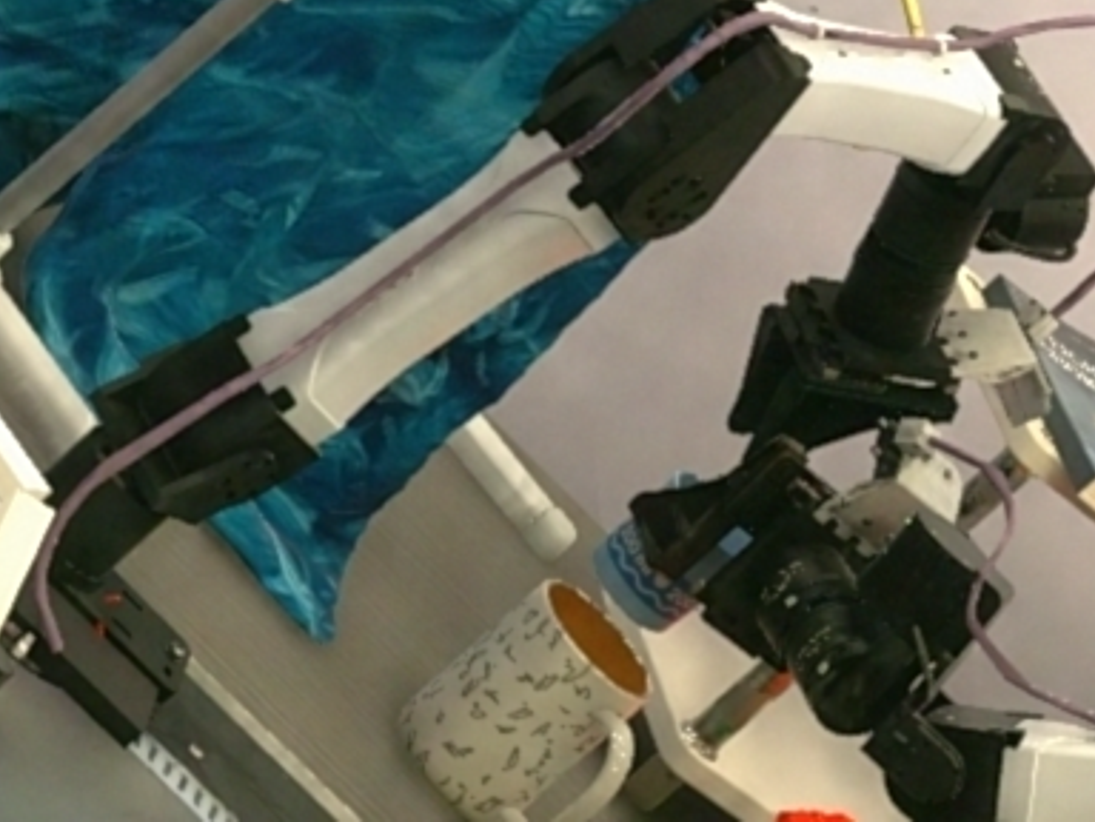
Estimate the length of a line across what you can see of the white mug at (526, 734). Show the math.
True size ≈ 14.3 cm
Endpoints: (448, 804), (629, 643)
Size in the image = √((629 - 448)² + (804 - 643)²) = 242 px
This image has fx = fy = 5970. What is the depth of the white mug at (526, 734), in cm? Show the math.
Depth = focal length · true size / size in the image = 5970 · 14.3 / 242 = 352.8 cm
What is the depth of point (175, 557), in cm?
331.9
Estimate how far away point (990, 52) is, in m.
3.273
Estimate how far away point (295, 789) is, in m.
3.206
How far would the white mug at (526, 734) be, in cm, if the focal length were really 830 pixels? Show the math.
Depth = focal length · true size / size in the image = 830 · 14.3 / 242 = 49.0 cm
